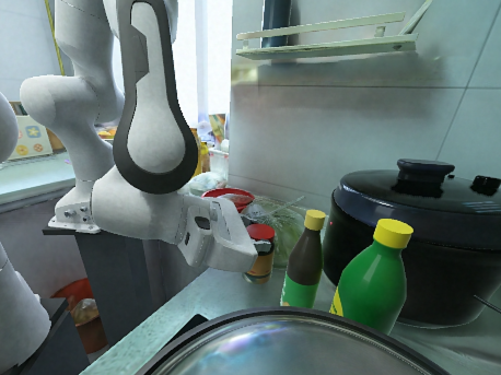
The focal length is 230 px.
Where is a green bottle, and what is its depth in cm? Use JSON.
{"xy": [373, 289], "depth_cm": 29.7}
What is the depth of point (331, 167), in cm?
69.1
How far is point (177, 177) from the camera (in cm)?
28.6
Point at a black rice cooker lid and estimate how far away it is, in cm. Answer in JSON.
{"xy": [435, 218], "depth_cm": 33.3}
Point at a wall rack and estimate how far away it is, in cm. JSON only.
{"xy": [402, 39], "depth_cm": 44.3}
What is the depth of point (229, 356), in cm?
17.6
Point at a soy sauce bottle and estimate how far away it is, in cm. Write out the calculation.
Pixel: (310, 262)
Edges: (288, 255), (323, 262)
Apparent span = sqrt((323 - 288)**2 + (262 - 255)**2) = 36 px
Real span ~ 5.5 cm
Depth = focal length * real span / apparent span = 230 * 5.5 / 36 = 35.1 cm
